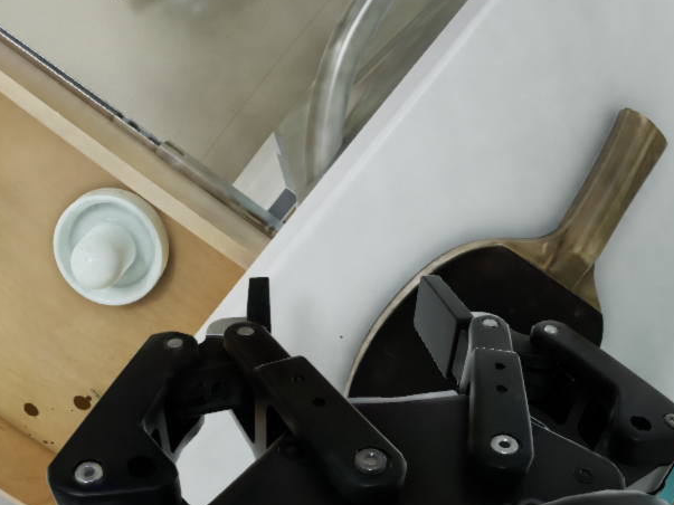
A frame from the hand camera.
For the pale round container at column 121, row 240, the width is 3.9 in.
